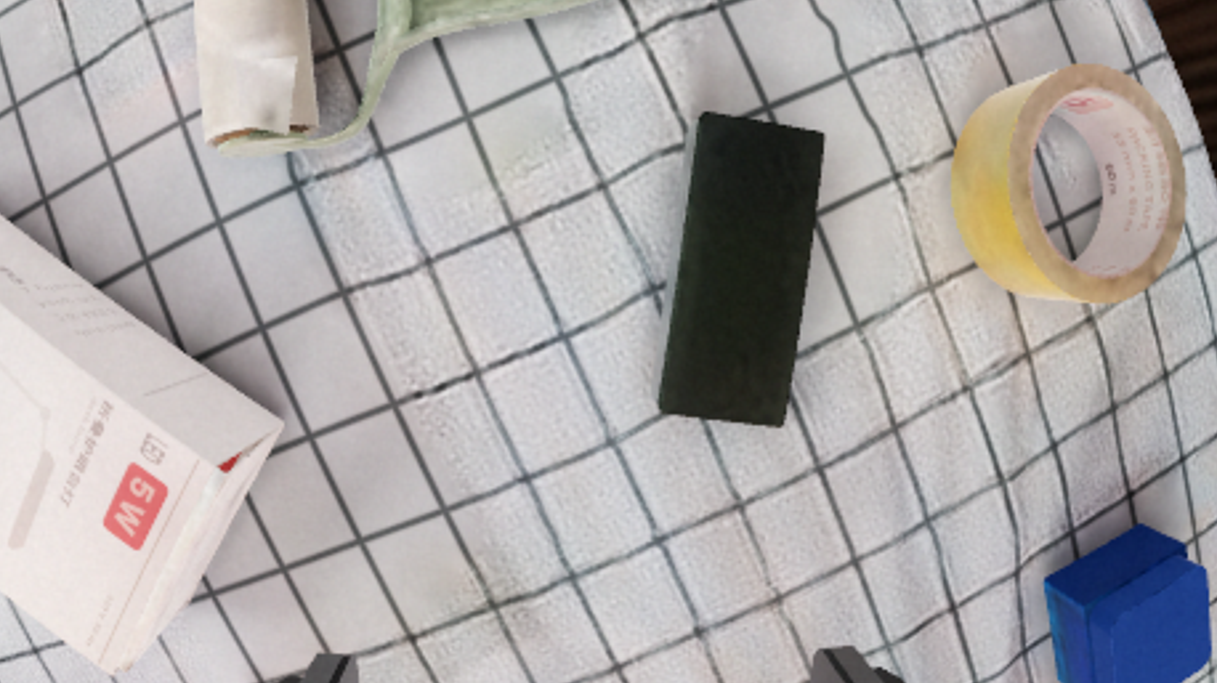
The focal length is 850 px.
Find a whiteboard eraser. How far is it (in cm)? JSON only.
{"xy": [729, 354], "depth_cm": 29.8}
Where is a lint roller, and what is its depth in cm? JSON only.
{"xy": [253, 11], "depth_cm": 28.3}
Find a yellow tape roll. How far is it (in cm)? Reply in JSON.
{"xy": [995, 216], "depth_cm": 29.2}
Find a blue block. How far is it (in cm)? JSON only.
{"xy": [1151, 625], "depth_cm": 27.8}
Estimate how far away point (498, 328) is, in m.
0.331
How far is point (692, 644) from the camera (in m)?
0.335
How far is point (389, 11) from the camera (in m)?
0.309
